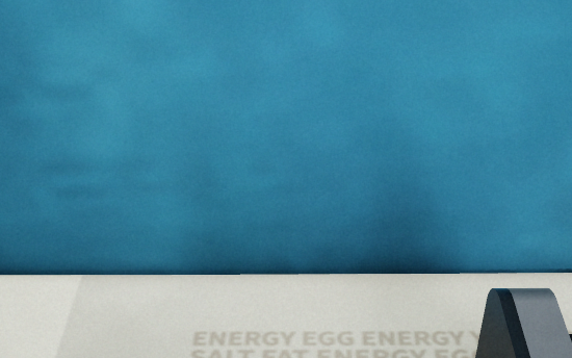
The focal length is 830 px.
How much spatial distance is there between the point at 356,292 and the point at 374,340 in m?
0.011

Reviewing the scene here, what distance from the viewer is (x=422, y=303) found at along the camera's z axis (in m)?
0.133

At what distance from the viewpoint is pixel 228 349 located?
12.6 centimetres

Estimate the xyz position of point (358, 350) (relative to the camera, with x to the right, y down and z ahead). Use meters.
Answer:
(0.011, 0.026, 0.125)

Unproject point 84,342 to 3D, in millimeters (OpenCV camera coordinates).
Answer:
(-31, 25, 128)

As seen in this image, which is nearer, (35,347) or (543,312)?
(543,312)

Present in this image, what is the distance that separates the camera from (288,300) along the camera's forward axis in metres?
0.134

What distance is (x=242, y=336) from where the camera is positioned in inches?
5.05

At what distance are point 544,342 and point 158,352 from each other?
60 mm

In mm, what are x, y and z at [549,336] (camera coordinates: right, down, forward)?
(29, 17, 91)

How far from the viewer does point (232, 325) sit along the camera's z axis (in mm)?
130

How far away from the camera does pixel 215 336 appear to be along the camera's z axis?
128 mm

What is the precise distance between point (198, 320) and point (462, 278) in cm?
4.4

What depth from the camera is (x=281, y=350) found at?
0.126 metres

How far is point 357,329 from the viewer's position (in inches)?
5.07

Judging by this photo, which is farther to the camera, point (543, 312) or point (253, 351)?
point (253, 351)

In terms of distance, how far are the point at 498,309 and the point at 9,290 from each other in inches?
3.23

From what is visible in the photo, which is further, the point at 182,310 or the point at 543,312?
the point at 182,310

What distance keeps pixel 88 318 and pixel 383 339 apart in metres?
0.047

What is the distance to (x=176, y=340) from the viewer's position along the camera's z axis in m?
0.128
